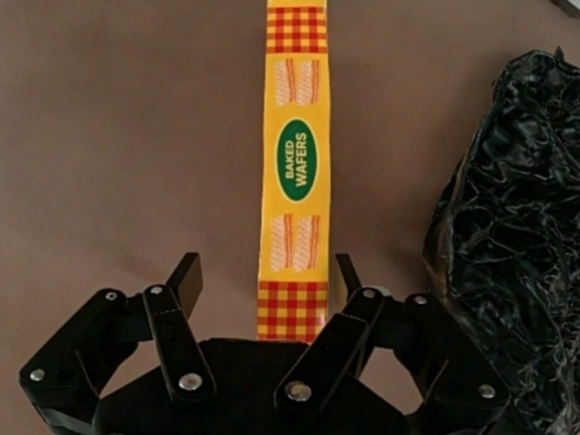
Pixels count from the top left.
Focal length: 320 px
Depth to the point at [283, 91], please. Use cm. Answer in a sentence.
Seen from the camera, the point at [283, 91] lies at a depth of 15.9cm.

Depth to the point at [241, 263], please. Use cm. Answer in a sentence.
Seen from the camera, the point at [241, 263] lies at a depth of 24.5cm.

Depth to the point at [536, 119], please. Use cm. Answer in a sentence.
Seen from the camera, the point at [536, 119] lies at a depth of 20.2cm.

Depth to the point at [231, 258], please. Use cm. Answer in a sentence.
Seen from the camera, the point at [231, 258] lies at a depth of 24.5cm.

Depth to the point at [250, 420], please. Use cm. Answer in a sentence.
Seen from the camera, the point at [250, 420] lies at a depth of 6.6cm.

